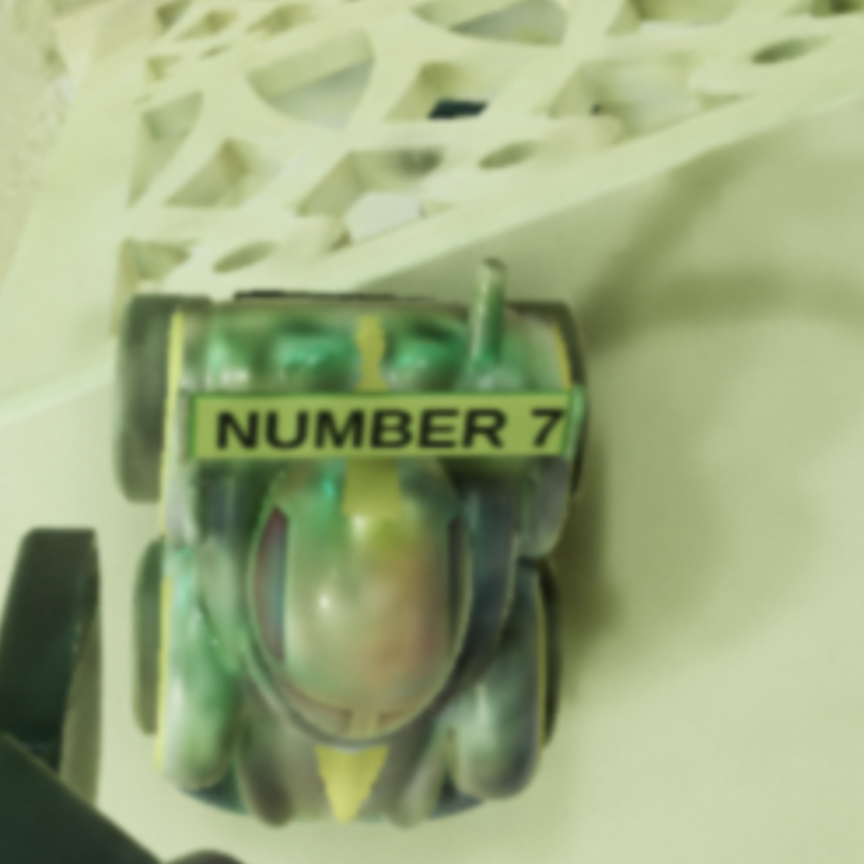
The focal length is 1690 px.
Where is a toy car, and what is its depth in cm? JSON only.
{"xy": [327, 683], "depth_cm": 21.1}
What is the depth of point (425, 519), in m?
0.210
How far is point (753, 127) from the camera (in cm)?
24.8
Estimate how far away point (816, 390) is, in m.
0.256
